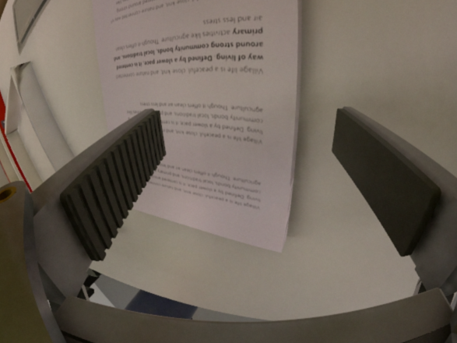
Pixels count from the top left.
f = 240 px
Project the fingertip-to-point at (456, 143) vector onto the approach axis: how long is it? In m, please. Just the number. 0.029
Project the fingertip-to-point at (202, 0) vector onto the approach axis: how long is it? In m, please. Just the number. 0.084
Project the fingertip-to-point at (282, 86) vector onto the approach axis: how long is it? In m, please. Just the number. 0.063
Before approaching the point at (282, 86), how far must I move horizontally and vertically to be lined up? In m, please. 0.025 right; 0.006 up
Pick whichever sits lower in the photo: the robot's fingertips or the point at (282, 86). the robot's fingertips
